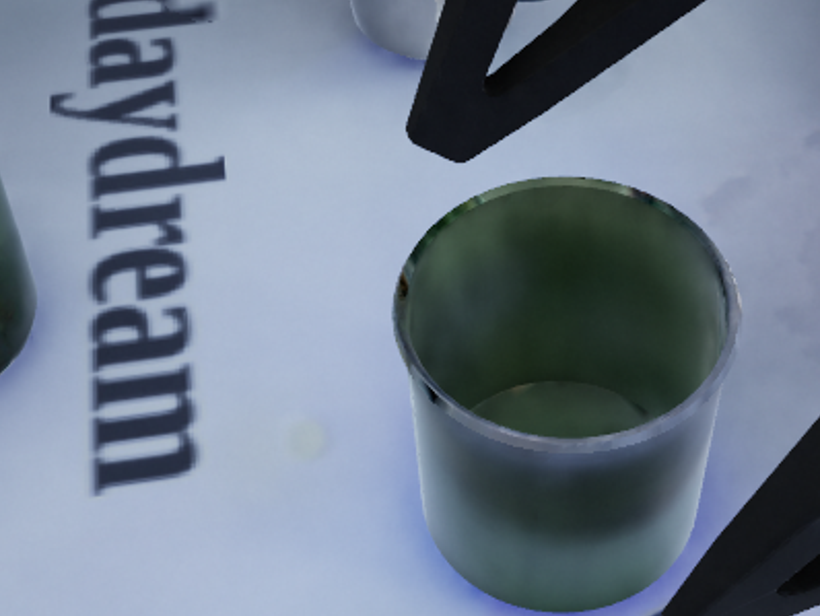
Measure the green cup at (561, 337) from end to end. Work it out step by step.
Physical span ≈ 10.2 cm
Endpoints: (495, 599), (601, 179)
Span in the image = √((601 - 495)² + (599 - 179)²) = 433 px
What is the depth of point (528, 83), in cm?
27.6
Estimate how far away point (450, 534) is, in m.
0.373
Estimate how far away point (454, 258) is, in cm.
36.6
